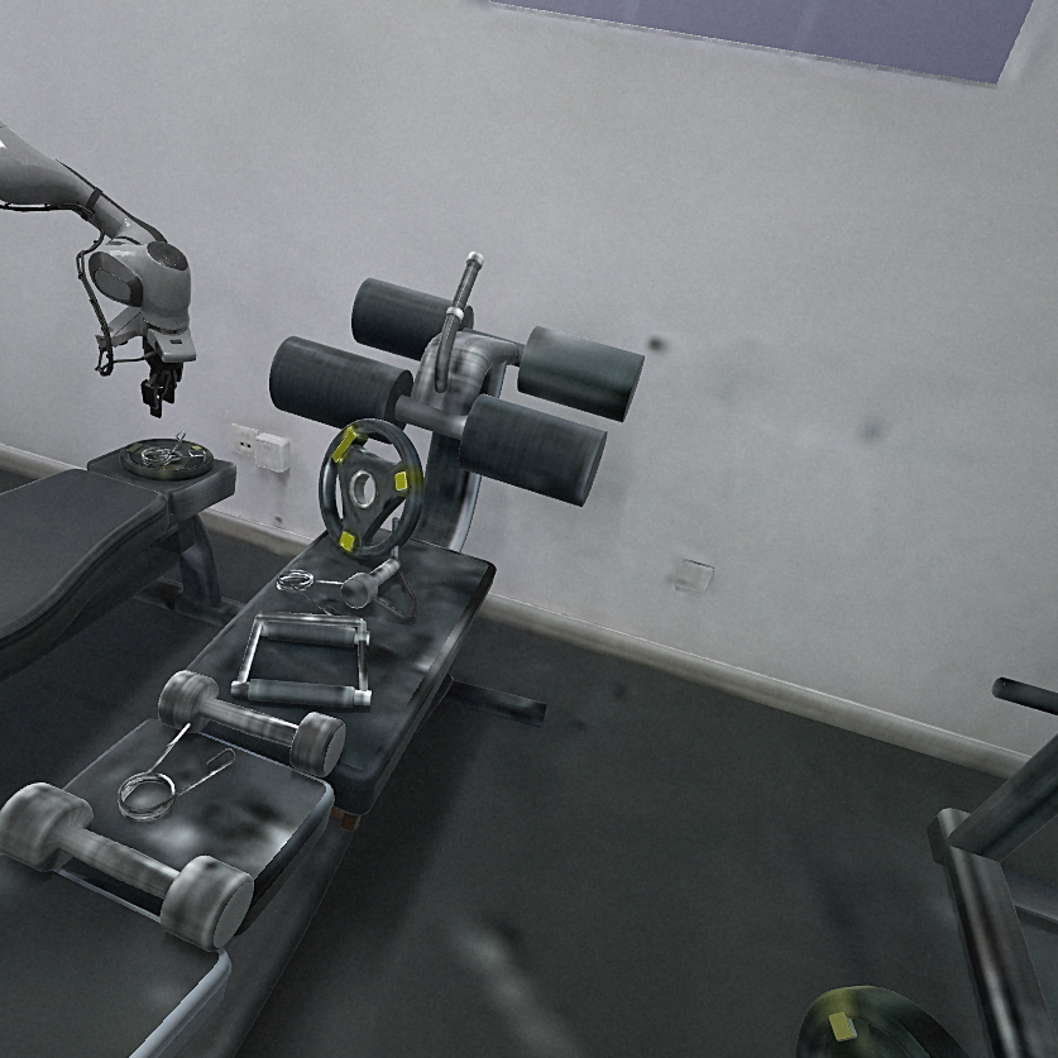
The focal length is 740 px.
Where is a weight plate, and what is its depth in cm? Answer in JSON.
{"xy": [348, 451], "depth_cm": 140.9}
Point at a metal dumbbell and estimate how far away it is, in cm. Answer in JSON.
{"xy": [58, 826], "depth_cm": 77.6}
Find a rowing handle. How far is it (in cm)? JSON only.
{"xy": [316, 631], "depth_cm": 117.9}
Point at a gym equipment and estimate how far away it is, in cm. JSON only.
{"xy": [365, 583], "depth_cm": 125.7}
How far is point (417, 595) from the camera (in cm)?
136.9
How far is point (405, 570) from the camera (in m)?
1.44
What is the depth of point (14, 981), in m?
0.70
